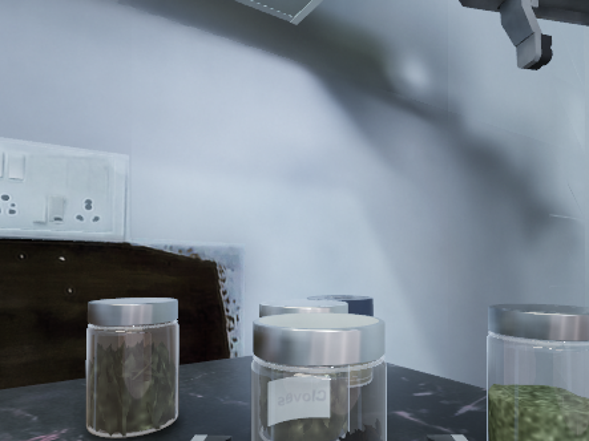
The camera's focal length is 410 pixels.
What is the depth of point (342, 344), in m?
0.21
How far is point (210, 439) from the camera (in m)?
0.16
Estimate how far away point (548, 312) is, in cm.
28.2
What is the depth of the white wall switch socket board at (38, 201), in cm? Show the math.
Real span ≈ 15.4 cm
Endpoints: (37, 239), (40, 142)
Apparent span = √((40 − 37)² + (239 − 142)²) = 97 px
Depth = focal length × real span ÷ apparent span = 410 × 15.4 ÷ 97 = 65.1 cm
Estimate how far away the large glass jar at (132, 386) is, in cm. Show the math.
Real span ≈ 9.5 cm
Endpoints: (132, 325), (132, 437)
Apparent span = 437 − 325 = 112 px
Depth = focal length × real span ÷ apparent span = 410 × 9.5 ÷ 112 = 34.8 cm
